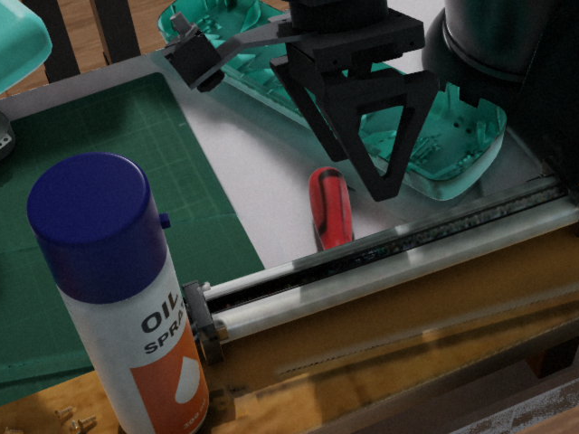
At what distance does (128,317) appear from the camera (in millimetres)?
448

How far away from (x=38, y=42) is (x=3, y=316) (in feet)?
0.808

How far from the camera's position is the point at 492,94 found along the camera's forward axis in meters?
0.785

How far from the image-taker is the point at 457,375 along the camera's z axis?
58.8cm

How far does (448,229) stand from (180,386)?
214 mm

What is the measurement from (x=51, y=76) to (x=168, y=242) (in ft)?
2.353

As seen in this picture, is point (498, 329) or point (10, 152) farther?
point (10, 152)

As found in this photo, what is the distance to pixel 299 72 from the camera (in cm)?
54.5

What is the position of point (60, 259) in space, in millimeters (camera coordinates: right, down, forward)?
(-101, 19, 413)

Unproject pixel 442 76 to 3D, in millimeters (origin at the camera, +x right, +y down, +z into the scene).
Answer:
(133, -122, 814)

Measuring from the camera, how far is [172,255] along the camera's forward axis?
735 millimetres

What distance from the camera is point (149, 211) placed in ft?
1.376

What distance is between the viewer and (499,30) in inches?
28.91

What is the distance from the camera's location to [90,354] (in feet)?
1.610

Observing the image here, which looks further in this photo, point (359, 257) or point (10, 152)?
point (10, 152)

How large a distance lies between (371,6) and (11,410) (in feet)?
1.082

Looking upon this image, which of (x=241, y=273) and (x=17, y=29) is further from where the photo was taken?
(x=241, y=273)
